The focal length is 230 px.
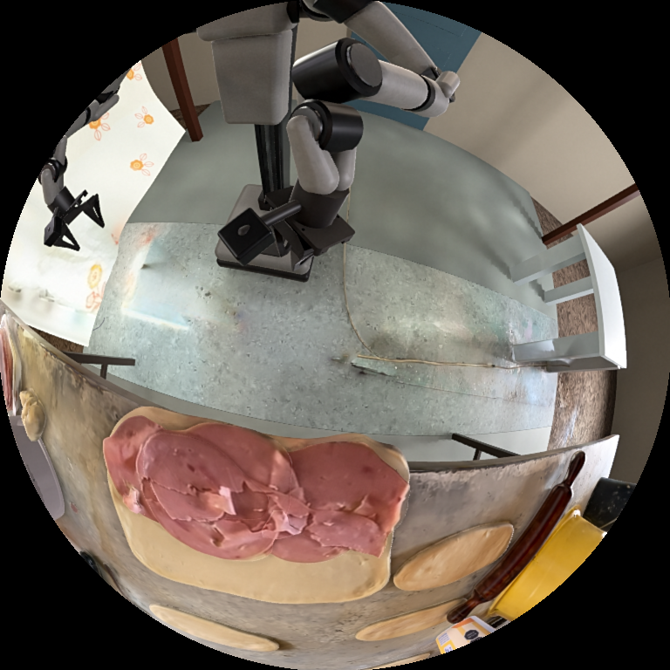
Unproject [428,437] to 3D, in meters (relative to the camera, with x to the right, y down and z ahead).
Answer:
(0.536, 0.585, 1.164)

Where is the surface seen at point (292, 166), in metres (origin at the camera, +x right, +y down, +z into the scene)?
(-0.287, -1.144, 1.267)

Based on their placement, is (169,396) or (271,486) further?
(169,396)

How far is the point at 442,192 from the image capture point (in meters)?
1.44

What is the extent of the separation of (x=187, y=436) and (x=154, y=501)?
0.10m

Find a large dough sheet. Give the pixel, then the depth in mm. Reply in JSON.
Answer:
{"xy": [350, 577], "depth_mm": 160}

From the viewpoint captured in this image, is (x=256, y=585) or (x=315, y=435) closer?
(x=256, y=585)

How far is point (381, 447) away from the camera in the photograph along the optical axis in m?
0.19

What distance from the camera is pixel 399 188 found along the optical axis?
1.37 m

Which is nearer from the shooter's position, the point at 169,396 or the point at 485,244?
the point at 169,396

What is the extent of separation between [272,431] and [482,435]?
1.31 m

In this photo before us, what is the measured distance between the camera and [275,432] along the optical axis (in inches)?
41.26

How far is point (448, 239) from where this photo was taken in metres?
1.37

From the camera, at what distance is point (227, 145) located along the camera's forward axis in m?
1.22

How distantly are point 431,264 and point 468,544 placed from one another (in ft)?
4.60

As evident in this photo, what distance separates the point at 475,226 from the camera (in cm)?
144.6

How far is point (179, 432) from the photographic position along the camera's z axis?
15.7 cm

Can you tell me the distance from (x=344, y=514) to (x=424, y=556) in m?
0.14
